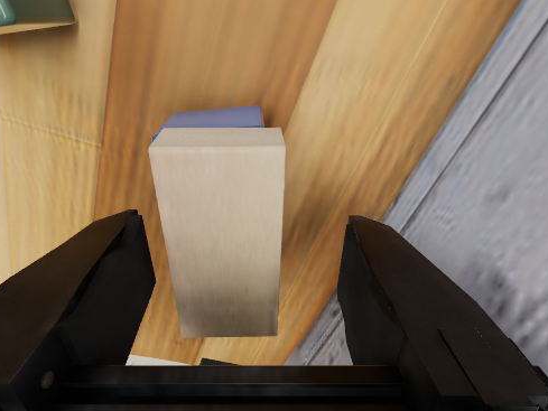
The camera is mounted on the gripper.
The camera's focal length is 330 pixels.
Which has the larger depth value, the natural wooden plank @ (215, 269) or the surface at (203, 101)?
The surface at (203, 101).
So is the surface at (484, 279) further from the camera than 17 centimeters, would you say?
No.
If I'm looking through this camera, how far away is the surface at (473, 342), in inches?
2.0 inches.
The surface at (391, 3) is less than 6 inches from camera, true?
Yes.
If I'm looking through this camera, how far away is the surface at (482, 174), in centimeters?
9.3 centimeters.
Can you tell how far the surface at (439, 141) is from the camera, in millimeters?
114 millimeters.
